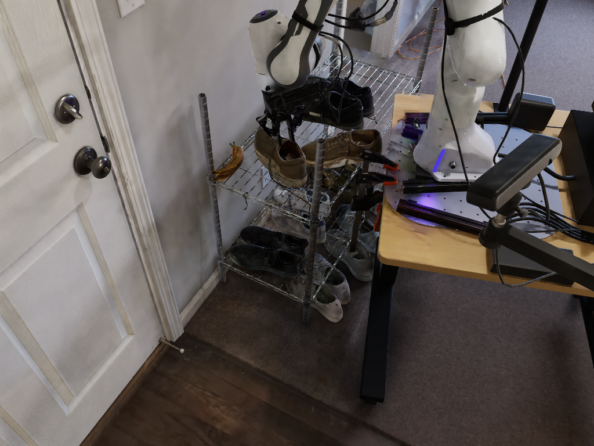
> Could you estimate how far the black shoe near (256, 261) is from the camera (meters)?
~1.92 m
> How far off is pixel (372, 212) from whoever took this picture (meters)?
~2.38 m
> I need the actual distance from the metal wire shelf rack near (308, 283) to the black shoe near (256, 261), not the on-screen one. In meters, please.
~0.25 m
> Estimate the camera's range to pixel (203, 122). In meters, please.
~1.50 m
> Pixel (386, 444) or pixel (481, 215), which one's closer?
Pixel (481, 215)
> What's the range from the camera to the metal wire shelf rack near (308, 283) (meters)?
~1.77 m
